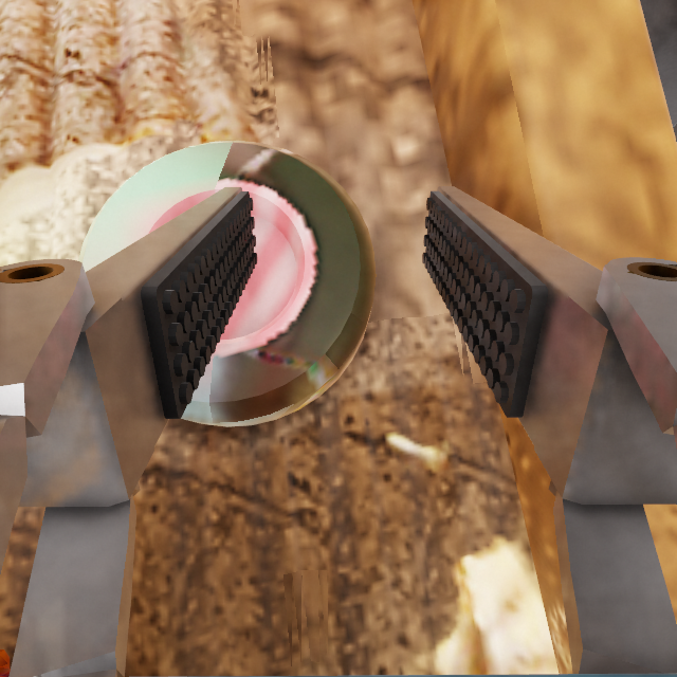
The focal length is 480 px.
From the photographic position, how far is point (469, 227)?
3.50 inches

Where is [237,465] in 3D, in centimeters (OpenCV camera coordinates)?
(-3.2, 4.0, 15.2)

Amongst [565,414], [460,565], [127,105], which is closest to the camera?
[565,414]

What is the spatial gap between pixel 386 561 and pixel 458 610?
0.081 ft

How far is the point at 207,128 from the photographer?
0.180 m

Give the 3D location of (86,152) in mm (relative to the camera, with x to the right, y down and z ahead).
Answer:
(-93, -68, 177)

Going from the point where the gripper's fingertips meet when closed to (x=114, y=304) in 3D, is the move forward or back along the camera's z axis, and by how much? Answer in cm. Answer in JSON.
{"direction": "back", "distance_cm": 7.7}

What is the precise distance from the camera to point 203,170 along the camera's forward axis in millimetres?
146

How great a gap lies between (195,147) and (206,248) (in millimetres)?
80

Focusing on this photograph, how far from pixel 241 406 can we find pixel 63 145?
127mm

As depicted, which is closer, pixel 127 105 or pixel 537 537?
pixel 537 537

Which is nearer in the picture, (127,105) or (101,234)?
(101,234)

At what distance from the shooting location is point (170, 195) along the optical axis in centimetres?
14.4

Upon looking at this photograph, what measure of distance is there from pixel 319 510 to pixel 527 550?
0.064m

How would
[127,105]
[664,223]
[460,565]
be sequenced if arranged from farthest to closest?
[127,105] → [460,565] → [664,223]

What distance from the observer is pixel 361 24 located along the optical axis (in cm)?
19.2

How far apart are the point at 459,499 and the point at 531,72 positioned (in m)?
0.127

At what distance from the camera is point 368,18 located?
0.194 m

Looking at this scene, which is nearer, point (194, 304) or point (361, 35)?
point (194, 304)

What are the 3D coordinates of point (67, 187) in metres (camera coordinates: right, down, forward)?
(-0.098, -0.055, 0.174)

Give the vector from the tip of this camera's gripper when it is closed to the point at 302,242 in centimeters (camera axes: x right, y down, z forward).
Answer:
(-1.1, 0.2, 1.0)

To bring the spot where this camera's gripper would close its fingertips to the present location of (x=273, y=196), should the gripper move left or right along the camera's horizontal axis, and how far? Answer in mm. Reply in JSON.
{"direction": "left", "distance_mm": 20}

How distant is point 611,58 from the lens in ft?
0.438

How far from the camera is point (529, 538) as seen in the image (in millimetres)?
146

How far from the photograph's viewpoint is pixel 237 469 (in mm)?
151

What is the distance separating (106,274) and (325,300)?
0.078 m

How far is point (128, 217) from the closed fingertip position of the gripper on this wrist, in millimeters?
64
